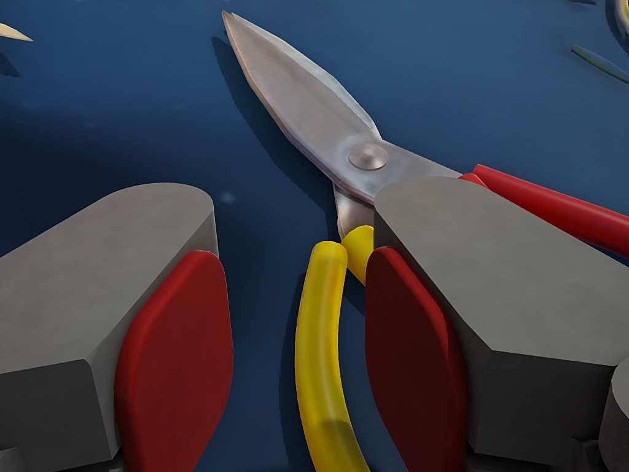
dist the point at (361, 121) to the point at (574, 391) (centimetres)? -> around 14.0 centimetres
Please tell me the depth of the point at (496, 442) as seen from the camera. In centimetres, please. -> around 8.6 centimetres
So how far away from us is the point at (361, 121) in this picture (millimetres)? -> around 210 millimetres
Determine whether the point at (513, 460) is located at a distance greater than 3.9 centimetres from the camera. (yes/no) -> yes
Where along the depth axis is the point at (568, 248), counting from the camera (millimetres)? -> around 98 millimetres
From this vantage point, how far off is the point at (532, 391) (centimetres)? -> around 8.1 centimetres
